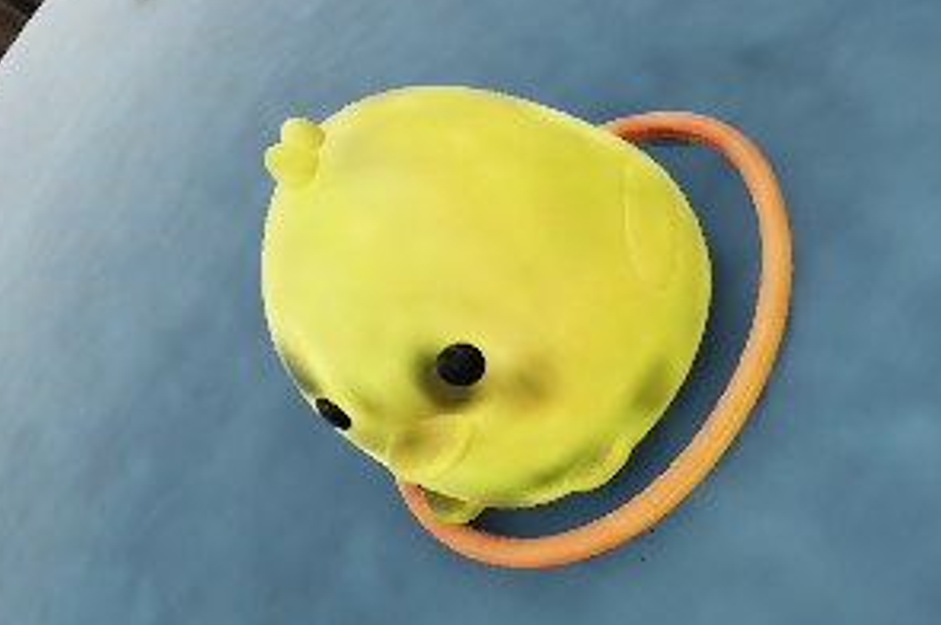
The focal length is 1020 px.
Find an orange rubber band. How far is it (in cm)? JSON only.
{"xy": [719, 435], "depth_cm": 7.1}
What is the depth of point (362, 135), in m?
0.076
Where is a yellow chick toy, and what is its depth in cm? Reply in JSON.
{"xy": [499, 253], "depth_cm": 7.1}
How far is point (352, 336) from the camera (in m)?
0.073
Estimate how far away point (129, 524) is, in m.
0.132
